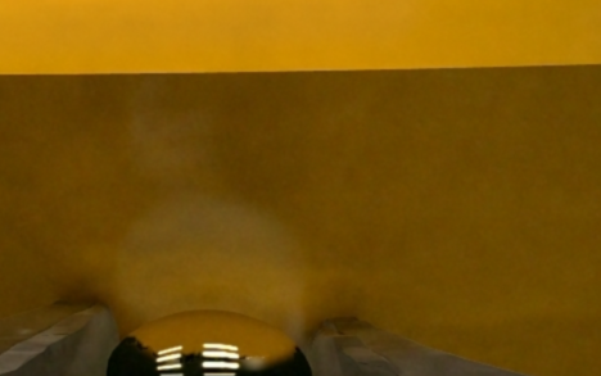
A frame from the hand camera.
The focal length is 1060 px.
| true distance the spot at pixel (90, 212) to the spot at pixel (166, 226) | 0.3 in. |
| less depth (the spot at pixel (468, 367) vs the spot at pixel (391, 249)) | The spot at pixel (468, 367). |
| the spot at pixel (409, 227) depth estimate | 3.9 in. |
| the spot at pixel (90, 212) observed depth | 3.7 in. |
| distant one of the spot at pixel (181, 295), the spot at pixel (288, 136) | The spot at pixel (181, 295). |
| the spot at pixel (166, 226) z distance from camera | 3.8 in. |
